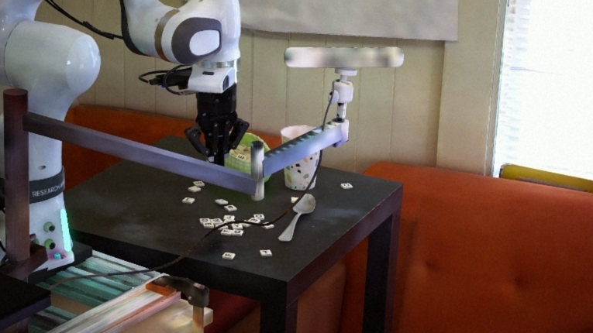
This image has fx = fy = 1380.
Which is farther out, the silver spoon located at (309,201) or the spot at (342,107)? the silver spoon located at (309,201)
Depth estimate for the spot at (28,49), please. 2.11 metres
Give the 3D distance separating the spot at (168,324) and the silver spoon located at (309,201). 0.56 metres
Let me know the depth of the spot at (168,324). 2.16 metres
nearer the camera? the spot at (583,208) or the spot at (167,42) the spot at (167,42)
